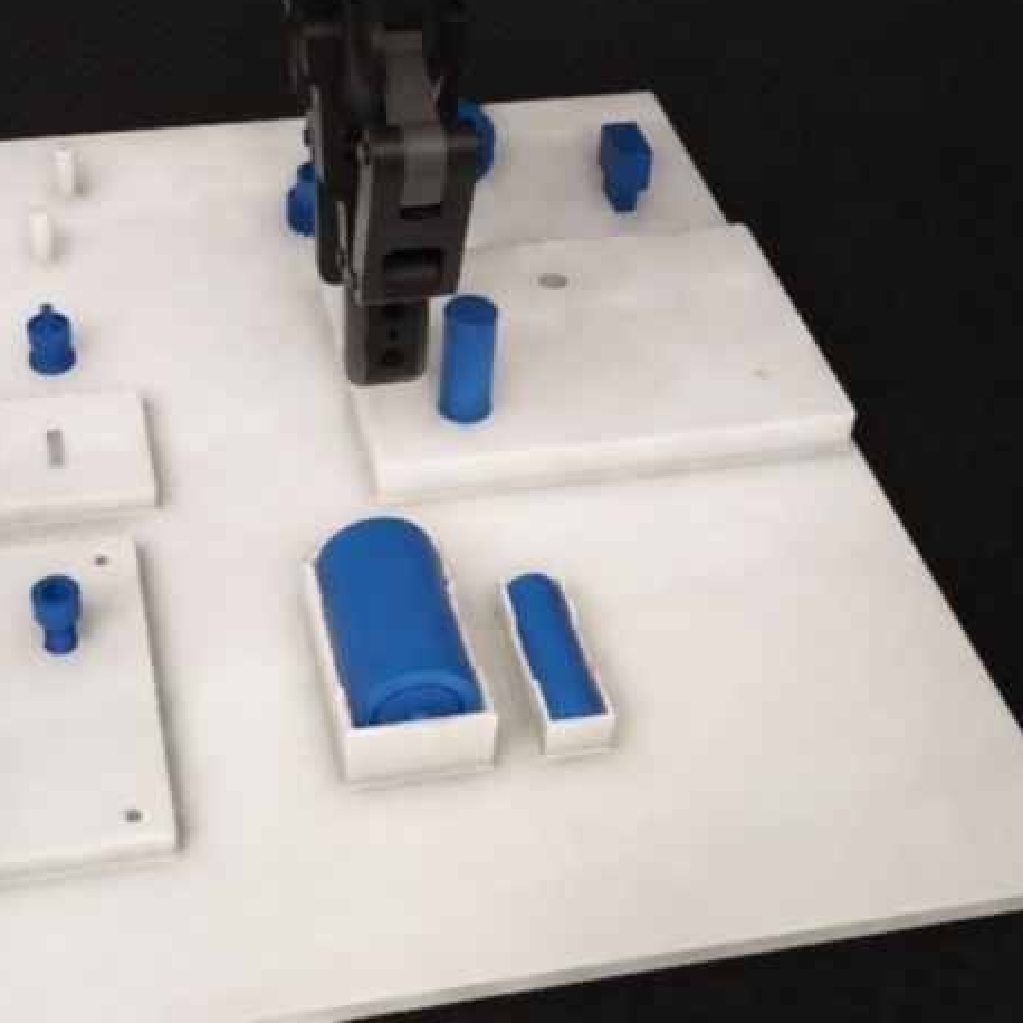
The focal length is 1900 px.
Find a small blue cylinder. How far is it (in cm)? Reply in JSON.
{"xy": [59, 595], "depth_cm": 49.9}
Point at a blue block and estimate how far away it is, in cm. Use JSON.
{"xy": [622, 186], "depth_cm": 67.3}
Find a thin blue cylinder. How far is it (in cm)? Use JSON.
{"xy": [543, 646], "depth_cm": 50.4}
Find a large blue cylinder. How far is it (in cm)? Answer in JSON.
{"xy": [380, 651], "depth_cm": 47.7}
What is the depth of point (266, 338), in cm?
62.1
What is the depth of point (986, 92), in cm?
77.0
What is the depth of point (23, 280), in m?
0.639
